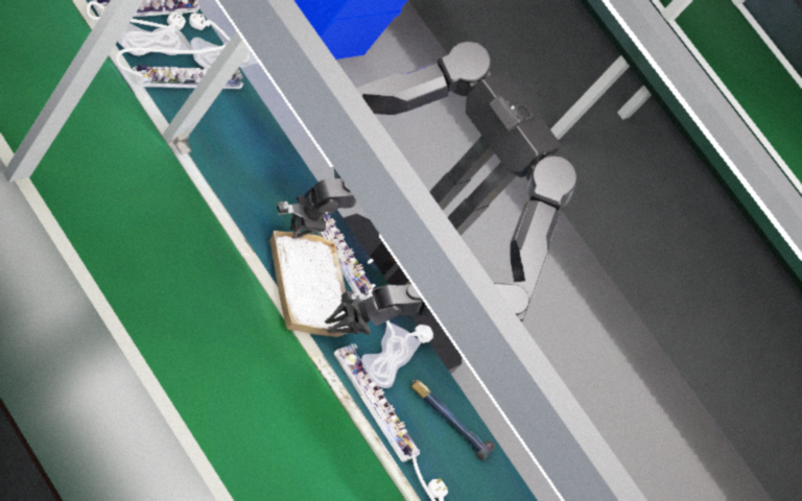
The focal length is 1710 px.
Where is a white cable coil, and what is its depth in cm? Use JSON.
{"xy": [399, 338], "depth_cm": 455.4}
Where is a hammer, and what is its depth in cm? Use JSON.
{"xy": [488, 446], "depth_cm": 450.5}
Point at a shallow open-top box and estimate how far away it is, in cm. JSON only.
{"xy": [282, 292], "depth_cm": 443.0}
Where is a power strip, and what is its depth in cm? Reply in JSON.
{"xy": [172, 76], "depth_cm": 468.1}
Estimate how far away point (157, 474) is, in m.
3.913
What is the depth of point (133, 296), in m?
4.187
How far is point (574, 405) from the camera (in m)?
2.906
